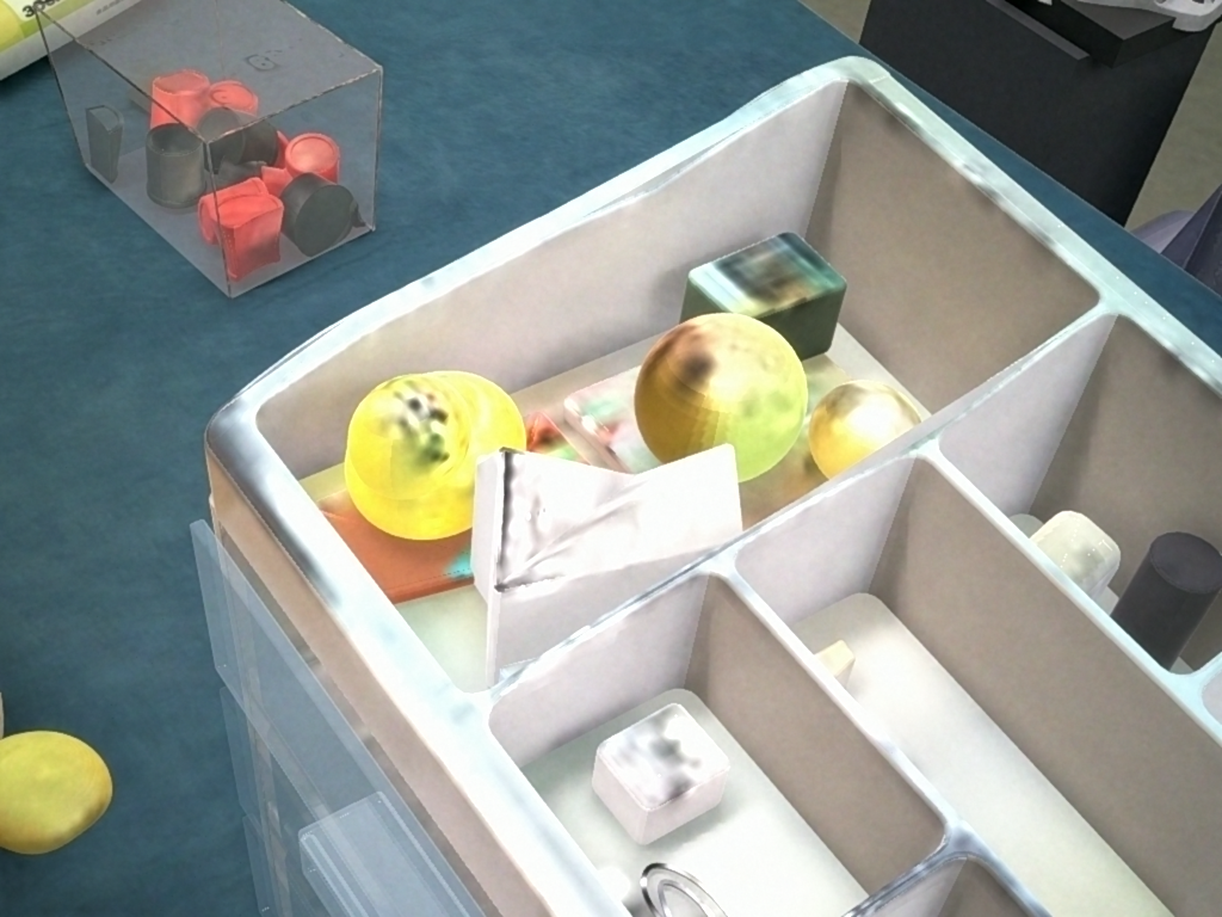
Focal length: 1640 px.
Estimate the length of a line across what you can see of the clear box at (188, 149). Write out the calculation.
Actual span ~ 12.7 cm
Opposite edges: (78, 149), (378, 149)
Apparent span = 378 - 78 = 300 px
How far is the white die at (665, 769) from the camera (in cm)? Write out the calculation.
Actual span ~ 2.2 cm
Opposite edges: (605, 804), (714, 742)
Apparent span = sqrt((714 - 605)**2 + (804 - 742)**2) = 125 px
Distance = focal length * actual span / apparent span = 1640 * 2.2 / 125 = 28.9 cm
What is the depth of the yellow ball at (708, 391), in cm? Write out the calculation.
Actual span ~ 3.3 cm
Opposite edges: (638, 375), (805, 413)
Apparent span = sqrt((805 - 638)**2 + (413 - 375)**2) = 171 px
Distance = focal length * actual span / apparent span = 1640 * 3.3 / 171 = 31.6 cm
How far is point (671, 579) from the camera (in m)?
0.278
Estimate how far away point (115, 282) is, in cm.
63.6
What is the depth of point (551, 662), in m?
0.269
